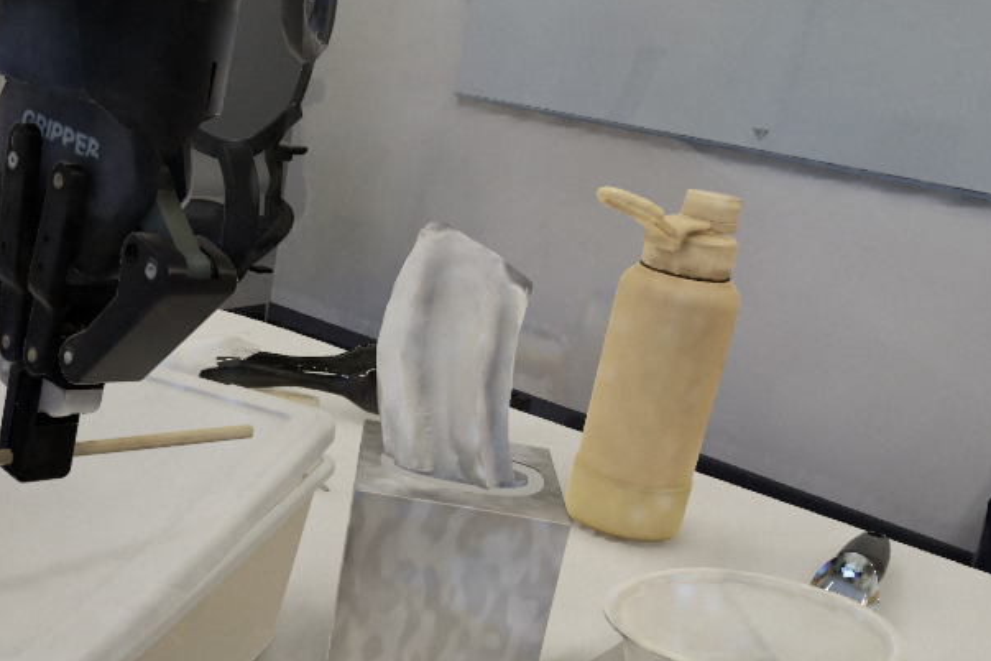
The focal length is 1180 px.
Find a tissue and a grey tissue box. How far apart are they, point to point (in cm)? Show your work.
Tissue: pixel (454, 281), depth ≈ 61.0 cm
Grey tissue box: pixel (400, 627), depth ≈ 61.9 cm
Offset across the image ≈ 18.1 cm
Depth offset = 61.9 - 61.0 = 0.9 cm
Distance = sqrt(offset across the image^2 + depth offset^2) = sqrt(18.1^2 + 0.9^2) = 18.1 cm
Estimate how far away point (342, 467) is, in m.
0.973
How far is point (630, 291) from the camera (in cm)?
87.0
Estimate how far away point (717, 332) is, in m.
0.858
